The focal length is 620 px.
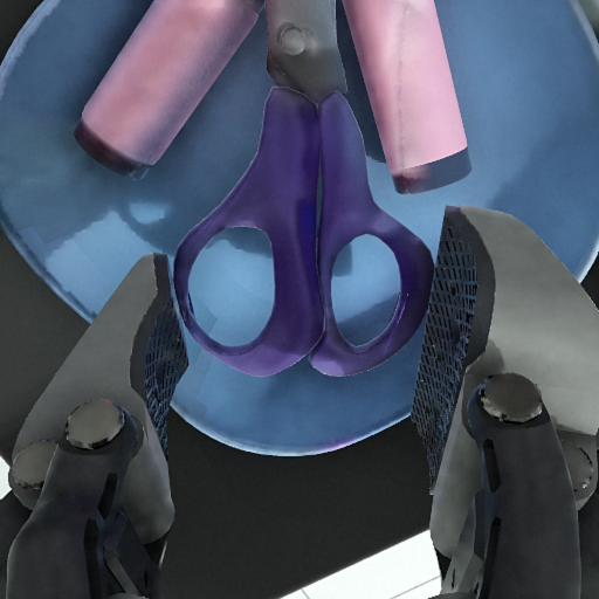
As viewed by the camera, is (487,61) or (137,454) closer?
(137,454)

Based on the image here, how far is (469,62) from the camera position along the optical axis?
14.3 centimetres

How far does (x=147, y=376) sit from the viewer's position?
0.11 meters

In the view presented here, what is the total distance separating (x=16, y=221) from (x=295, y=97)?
0.07m

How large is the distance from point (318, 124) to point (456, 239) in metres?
0.04

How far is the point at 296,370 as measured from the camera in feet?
0.54

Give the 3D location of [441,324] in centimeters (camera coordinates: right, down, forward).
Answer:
(2.6, 0.5, 11.1)

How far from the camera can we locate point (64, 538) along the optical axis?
0.07 meters

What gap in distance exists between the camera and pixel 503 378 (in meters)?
0.08

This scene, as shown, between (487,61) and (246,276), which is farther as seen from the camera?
(246,276)

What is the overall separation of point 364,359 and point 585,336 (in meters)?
0.06

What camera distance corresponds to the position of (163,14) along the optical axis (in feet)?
0.41

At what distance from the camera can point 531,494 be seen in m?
0.07

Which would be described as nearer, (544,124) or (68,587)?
(68,587)

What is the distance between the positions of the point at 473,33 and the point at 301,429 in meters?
0.10

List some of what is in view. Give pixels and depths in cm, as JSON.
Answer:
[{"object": "purple scissors", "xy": [348, 205], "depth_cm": 12.5}, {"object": "pink thread spool", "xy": [421, 71], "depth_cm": 12.6}]

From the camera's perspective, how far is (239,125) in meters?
0.15

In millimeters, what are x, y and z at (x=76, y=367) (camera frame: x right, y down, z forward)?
(-37, 11, 103)
